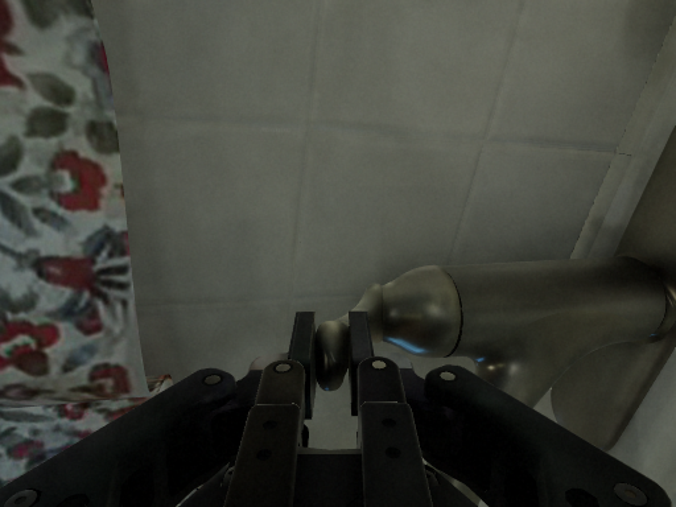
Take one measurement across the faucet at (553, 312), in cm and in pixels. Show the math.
True size ~ 6.9 cm
Edge pixels: (550, 260), (557, 380)
Size in pixels = sqrt((557 - 550)**2 + (380 - 260)**2) = 120 px
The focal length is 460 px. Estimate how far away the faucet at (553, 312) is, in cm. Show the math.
Distance = focal length * true size / size in pixels = 460 * 6.9 / 120 = 26.4 cm
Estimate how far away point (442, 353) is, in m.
0.24
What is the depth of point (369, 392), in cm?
11.9
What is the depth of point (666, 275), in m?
0.28
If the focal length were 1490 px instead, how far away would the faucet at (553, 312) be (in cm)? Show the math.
Distance = focal length * true size / size in pixels = 1490 * 6.9 / 120 = 85.7 cm
